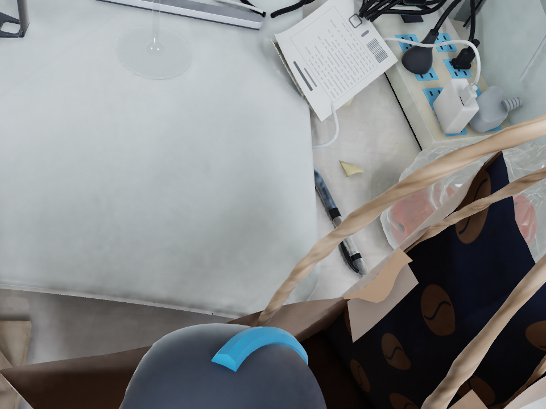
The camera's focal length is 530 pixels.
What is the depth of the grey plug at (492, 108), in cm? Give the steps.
Real span ≈ 3.9 cm
Opposite edges: (480, 95), (503, 120)
Span in pixels = sqrt((503 - 480)^2 + (120 - 95)^2) = 34 px
Depth = focal length * real span / span in pixels = 530 * 3.9 / 34 = 60.8 cm
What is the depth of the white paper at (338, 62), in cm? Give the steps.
Real span ≈ 9.8 cm
Opposite edges: (306, 17), (359, 91)
Span in pixels = sqrt((359 - 306)^2 + (91 - 17)^2) = 91 px
Depth = focal length * real span / span in pixels = 530 * 9.8 / 91 = 57.1 cm
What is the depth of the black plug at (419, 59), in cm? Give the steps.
Real span ≈ 3.7 cm
Opposite edges: (401, 58), (432, 61)
Span in pixels = sqrt((432 - 401)^2 + (61 - 58)^2) = 31 px
Depth = focal length * real span / span in pixels = 530 * 3.7 / 31 = 63.3 cm
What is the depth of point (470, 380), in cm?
30.3
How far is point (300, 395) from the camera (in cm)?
9.7
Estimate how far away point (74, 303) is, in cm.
43.6
